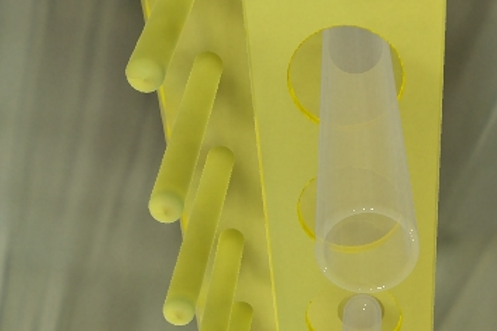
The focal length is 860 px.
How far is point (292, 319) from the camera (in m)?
0.207
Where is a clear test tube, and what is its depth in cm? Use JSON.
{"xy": [354, 185], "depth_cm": 11.2}
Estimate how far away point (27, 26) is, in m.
0.255
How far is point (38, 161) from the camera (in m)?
0.283
